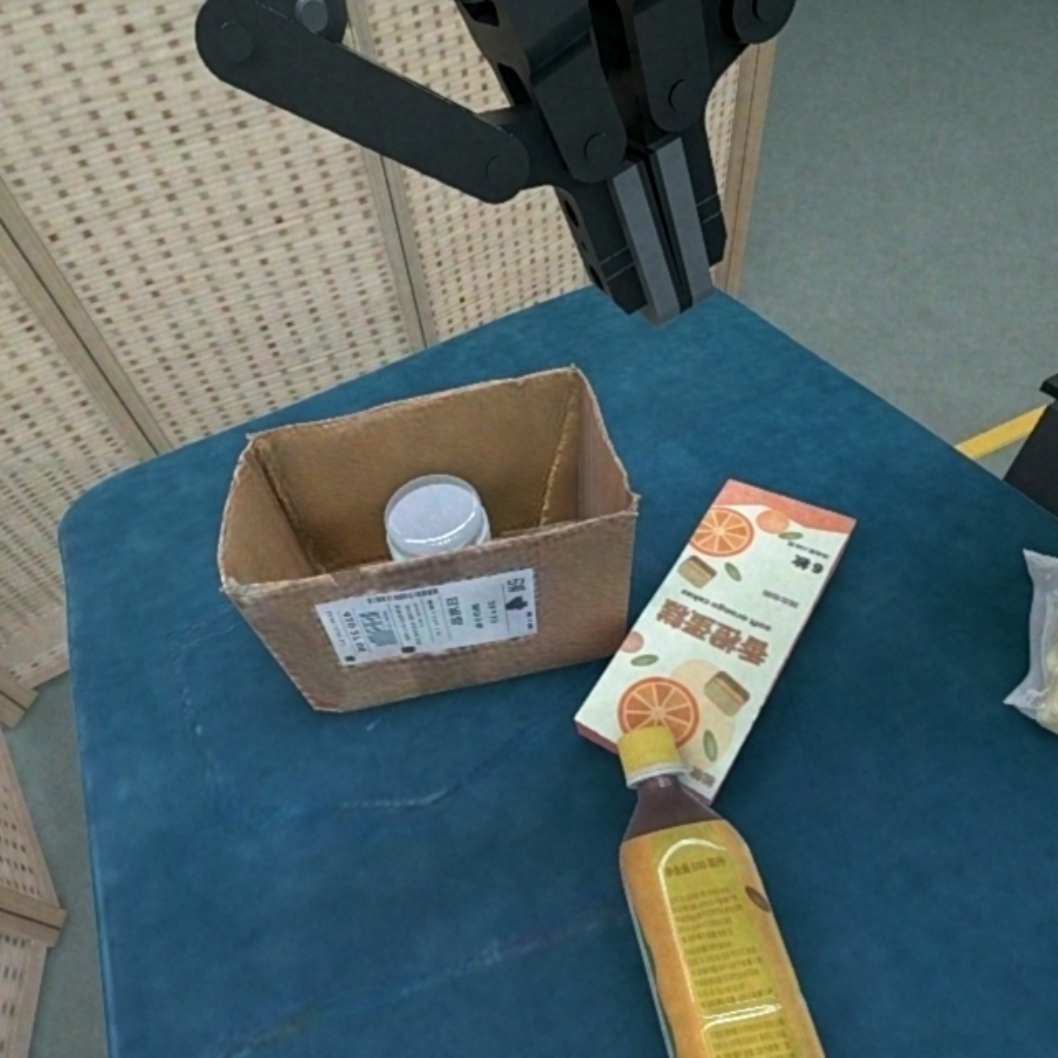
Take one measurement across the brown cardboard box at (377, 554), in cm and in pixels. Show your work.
Actual span ≈ 23.9 cm
Opposite edges: (220, 588), (641, 499)
Apparent span = √((641 − 220)² + (588 − 499)²) = 430 px
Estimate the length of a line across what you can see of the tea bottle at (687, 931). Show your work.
Actual span ≈ 6.3 cm
Opposite edges: (640, 948), (768, 903)
Apparent span = √((768 − 640)² + (948 − 903)²) = 136 px
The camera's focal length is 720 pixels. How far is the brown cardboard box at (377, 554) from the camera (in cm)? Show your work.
Distance = focal length × actual span / apparent span = 720 × 23.9 / 430 = 40.0 cm
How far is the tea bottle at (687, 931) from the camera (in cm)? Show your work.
Distance = focal length × actual span / apparent span = 720 × 6.3 / 136 = 33.4 cm
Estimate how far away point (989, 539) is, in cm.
50.6
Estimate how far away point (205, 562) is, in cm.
61.9
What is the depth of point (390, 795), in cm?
46.1
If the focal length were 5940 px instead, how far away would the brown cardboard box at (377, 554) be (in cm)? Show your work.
Distance = focal length × actual span / apparent span = 5940 × 23.9 / 430 = 330.2 cm
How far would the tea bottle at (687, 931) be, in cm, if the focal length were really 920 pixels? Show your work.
Distance = focal length × actual span / apparent span = 920 × 6.3 / 136 = 42.6 cm
